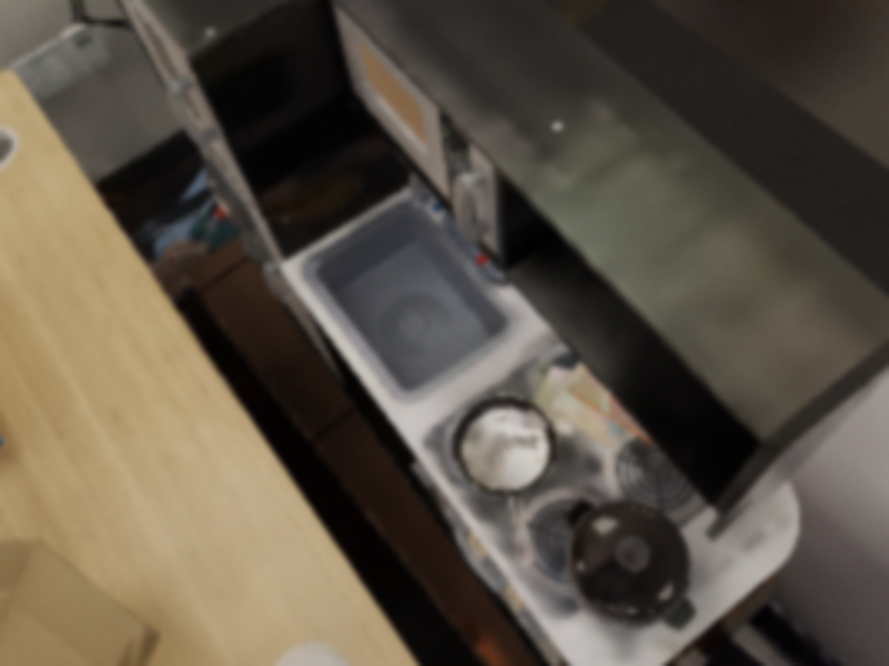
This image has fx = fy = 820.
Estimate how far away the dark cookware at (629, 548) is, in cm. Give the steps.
Actual span: about 11.6 cm
Endpoints: (629, 500), (629, 621)
Span in pixels = 621 - 500 = 121 px
Distance = focal length * actual span / span in pixels = 820 * 11.6 / 121 = 78.6 cm
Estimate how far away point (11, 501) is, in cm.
99.0
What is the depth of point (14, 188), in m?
1.209
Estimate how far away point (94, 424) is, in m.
1.027
